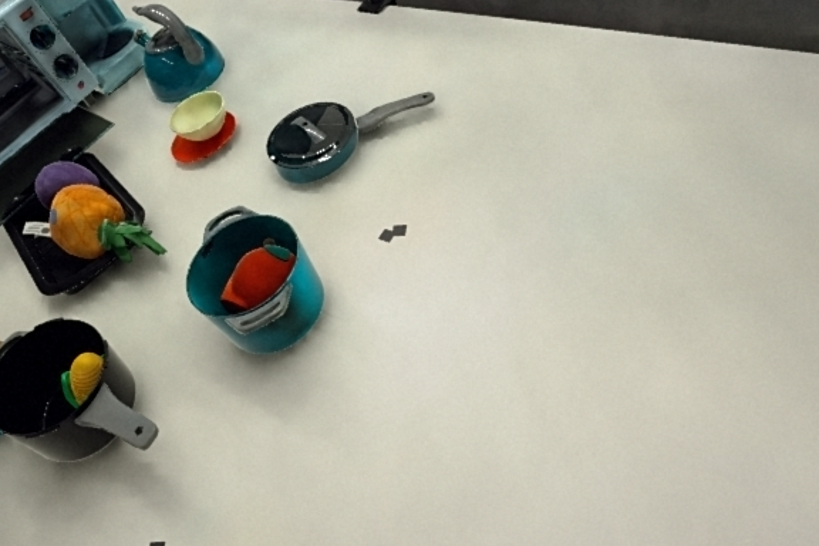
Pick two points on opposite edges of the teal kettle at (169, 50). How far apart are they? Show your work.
Actual size ~ 10.8 cm
Edges: (143, 56), (214, 42)
Size in pixels = sqrt((214 - 143)**2 + (56 - 42)**2) = 72 px
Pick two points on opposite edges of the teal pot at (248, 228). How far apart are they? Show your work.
Actual size ~ 14.1 cm
Edges: (204, 231), (310, 328)
Size in pixels = sqrt((310 - 204)**2 + (328 - 231)**2) = 144 px
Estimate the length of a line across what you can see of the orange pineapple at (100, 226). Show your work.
Actual size ~ 7.9 cm
Edges: (87, 258), (113, 198)
Size in pixels = sqrt((113 - 87)**2 + (258 - 198)**2) = 65 px
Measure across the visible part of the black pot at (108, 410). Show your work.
Actual size ~ 13.1 cm
Edges: (27, 331), (88, 456)
Size in pixels = sqrt((88 - 27)**2 + (456 - 331)**2) = 139 px
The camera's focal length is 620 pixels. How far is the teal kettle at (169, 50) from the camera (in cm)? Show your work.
Depth = focal length * actual size / size in pixels = 620 * 10.8 / 72 = 93.0 cm
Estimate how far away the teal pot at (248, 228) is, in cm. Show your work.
Depth = focal length * actual size / size in pixels = 620 * 14.1 / 144 = 60.7 cm
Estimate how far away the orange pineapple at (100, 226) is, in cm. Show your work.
Depth = focal length * actual size / size in pixels = 620 * 7.9 / 65 = 75.4 cm
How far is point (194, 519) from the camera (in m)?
0.52
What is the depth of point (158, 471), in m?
0.56
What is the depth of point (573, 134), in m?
0.65
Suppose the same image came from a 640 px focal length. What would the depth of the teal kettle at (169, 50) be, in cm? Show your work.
Depth = focal length * actual size / size in pixels = 640 * 10.8 / 72 = 96.0 cm
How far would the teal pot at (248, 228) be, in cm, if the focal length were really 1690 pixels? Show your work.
Depth = focal length * actual size / size in pixels = 1690 * 14.1 / 144 = 165.5 cm
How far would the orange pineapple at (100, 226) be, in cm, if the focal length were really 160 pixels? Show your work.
Depth = focal length * actual size / size in pixels = 160 * 7.9 / 65 = 19.4 cm
